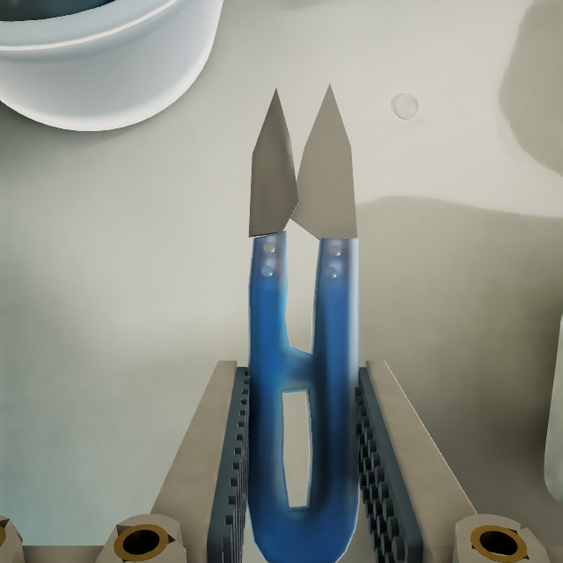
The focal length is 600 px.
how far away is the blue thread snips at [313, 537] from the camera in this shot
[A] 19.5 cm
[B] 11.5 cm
B

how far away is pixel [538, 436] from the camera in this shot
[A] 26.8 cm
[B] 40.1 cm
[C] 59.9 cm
A

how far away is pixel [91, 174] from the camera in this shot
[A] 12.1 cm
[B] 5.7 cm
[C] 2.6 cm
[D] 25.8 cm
D

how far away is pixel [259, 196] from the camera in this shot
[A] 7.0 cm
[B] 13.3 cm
B

